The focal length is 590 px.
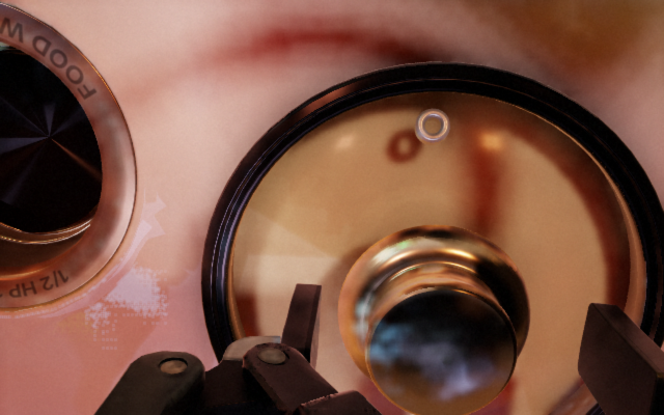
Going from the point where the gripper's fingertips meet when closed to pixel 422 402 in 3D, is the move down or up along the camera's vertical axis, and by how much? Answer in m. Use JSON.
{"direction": "down", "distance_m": 0.023}

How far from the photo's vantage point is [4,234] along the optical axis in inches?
9.96

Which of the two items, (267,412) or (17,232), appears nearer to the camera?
(267,412)

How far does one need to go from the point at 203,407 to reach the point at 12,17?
0.510ft

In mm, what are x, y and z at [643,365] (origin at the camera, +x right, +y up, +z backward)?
(68, -35, -129)

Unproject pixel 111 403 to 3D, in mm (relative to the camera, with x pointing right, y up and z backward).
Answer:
(-37, -33, -99)

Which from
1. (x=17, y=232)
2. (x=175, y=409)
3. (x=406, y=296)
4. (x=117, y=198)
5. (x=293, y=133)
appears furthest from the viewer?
(x=17, y=232)

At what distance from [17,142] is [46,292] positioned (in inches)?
3.00

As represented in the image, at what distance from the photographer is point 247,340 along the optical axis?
5.24 inches

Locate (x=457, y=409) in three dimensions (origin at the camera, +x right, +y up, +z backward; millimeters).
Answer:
(35, -57, -166)

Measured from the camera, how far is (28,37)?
19.7 cm

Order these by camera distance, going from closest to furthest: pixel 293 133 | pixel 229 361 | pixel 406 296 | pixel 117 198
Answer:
pixel 229 361
pixel 406 296
pixel 293 133
pixel 117 198

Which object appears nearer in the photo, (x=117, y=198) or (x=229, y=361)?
(x=229, y=361)

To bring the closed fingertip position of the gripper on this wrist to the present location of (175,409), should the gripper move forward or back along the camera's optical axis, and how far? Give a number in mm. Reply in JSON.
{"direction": "back", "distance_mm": 68}

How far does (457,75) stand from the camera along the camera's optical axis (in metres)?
0.17

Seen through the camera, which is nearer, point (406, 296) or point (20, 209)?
point (406, 296)

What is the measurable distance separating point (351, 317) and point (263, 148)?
5.9 centimetres

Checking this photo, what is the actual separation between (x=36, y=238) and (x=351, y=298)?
0.15 meters

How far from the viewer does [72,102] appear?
0.825 ft

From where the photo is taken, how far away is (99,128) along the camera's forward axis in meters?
0.21

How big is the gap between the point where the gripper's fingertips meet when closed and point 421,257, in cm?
1.8

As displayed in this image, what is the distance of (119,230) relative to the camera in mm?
216

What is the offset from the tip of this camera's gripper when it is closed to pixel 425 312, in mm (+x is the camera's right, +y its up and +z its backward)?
(-8, 3, 13)

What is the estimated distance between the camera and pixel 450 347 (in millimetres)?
158

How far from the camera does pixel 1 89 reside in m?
0.25

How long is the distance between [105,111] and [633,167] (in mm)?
172

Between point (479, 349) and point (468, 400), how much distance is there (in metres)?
0.02
